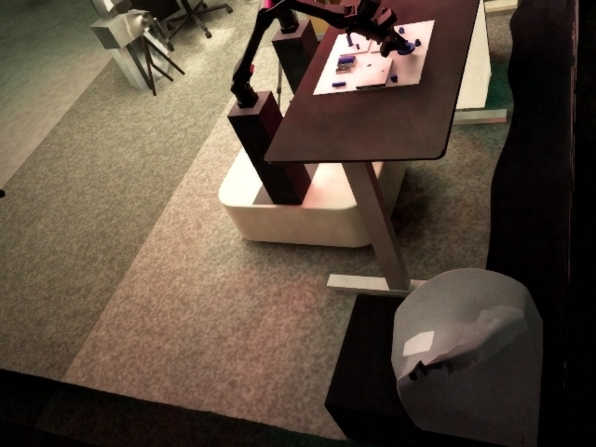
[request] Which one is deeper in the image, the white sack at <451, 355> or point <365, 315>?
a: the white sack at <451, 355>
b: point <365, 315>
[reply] b
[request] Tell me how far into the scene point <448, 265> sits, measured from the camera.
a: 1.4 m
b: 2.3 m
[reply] b
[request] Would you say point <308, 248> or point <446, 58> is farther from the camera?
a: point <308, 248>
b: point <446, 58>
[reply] a
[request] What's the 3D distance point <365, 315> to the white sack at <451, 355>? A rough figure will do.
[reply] 0.5 m
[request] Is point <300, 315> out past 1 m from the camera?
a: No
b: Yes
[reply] b
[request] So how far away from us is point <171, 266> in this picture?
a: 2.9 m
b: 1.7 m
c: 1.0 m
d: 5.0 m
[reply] a
